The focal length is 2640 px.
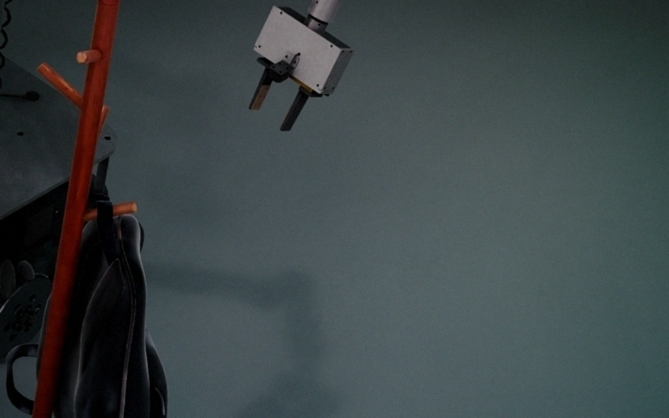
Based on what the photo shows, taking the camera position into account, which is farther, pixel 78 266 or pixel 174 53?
pixel 174 53

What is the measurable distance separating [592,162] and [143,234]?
1.187m

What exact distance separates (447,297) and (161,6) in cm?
109.7

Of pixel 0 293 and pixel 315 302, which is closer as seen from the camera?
pixel 0 293

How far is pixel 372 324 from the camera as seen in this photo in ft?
17.518

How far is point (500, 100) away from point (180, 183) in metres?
0.860

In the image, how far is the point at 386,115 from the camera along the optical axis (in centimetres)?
590.6

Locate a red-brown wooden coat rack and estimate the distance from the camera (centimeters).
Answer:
(109, 8), 387.0 centimeters

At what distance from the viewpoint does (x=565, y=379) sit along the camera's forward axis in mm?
5319

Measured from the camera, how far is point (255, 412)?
5073 millimetres

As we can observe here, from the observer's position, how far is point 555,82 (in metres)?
6.131

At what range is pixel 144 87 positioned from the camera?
581.5cm

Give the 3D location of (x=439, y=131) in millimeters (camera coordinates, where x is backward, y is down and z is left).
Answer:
(-5895, -173, -234)

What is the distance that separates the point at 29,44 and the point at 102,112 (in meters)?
1.799

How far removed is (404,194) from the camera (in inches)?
224.15

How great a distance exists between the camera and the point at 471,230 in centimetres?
564.0

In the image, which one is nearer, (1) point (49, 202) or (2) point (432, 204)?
(1) point (49, 202)

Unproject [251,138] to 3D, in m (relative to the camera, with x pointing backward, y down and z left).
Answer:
(-5.747, -0.154, 0.180)
